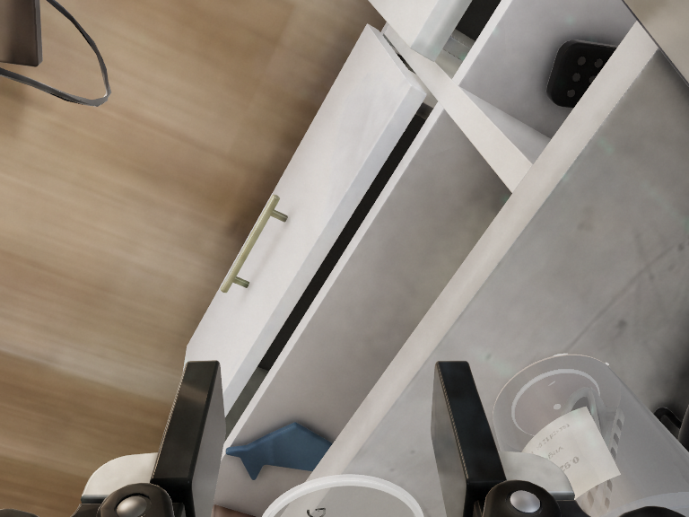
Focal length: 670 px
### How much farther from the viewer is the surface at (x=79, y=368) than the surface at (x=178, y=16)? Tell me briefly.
Close to 9.9 in.

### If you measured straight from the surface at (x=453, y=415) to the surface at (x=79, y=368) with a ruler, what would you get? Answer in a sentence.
I get 43.3 in.

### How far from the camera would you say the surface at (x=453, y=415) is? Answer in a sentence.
Its depth is about 5.1 in.

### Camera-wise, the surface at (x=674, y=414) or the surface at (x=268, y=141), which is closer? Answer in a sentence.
It's the surface at (x=674, y=414).

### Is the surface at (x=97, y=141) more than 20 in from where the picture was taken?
yep

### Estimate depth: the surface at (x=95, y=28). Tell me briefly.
33.9 in, roughly.

